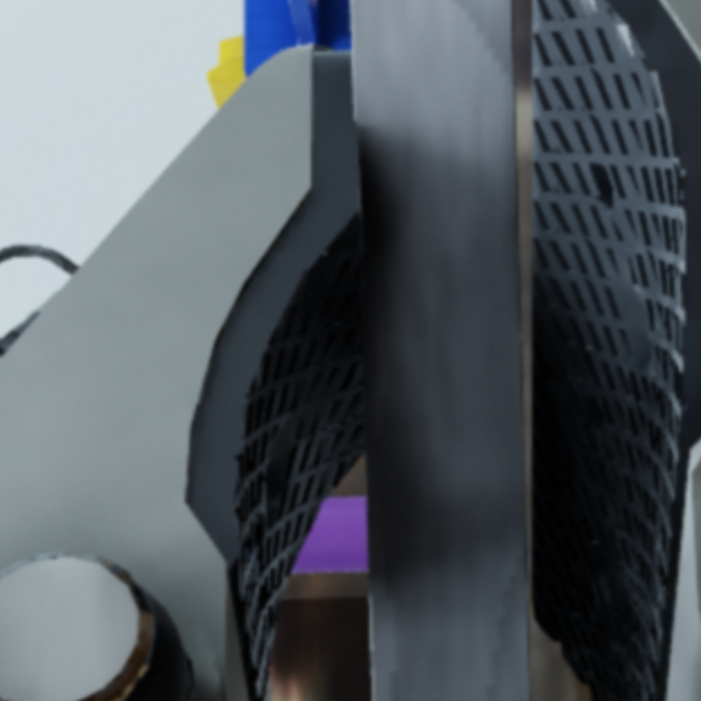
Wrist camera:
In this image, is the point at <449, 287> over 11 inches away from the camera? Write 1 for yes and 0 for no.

0

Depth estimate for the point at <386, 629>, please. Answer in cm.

11.8 centimeters

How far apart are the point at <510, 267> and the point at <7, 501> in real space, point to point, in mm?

32 millimeters

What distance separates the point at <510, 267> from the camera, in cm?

11.5 centimeters

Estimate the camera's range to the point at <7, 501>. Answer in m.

0.099 meters

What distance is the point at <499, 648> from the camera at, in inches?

4.6 inches

